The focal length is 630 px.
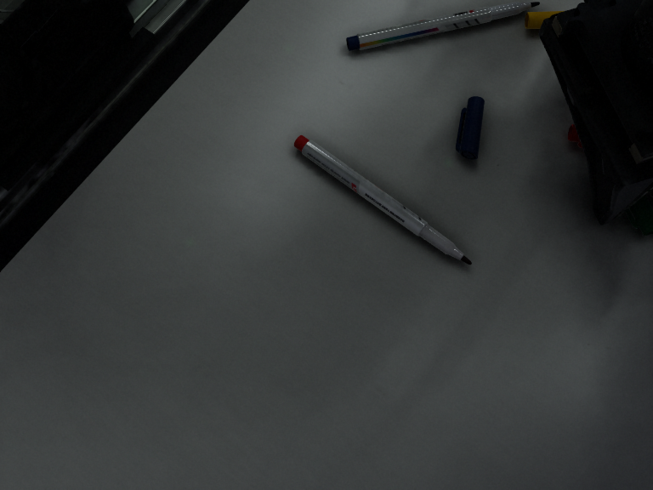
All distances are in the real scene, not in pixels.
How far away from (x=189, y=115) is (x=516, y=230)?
0.228 metres

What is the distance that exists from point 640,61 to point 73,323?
0.342 metres

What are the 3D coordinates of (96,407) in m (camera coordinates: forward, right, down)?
(0.368, -0.135, 0.095)

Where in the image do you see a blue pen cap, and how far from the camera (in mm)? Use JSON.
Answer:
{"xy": [477, 105], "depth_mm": 405}

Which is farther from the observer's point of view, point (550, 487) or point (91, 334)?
point (91, 334)

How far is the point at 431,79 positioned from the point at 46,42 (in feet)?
0.839

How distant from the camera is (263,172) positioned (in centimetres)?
41.0

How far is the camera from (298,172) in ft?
1.341

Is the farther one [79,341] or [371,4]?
[371,4]

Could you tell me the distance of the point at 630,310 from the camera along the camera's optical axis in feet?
1.219

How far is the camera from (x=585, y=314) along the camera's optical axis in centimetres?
37.2

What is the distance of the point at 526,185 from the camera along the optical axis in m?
0.399

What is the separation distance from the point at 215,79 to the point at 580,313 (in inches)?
11.07

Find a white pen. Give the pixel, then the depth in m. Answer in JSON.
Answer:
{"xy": [335, 168], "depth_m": 0.397}

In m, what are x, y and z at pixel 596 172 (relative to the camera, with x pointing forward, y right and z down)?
(0.374, 0.161, -0.043)

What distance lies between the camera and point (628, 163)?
31.6cm

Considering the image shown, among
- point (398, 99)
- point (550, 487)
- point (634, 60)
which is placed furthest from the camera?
point (398, 99)

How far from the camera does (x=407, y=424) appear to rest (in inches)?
14.08

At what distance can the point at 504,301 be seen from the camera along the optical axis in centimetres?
37.7
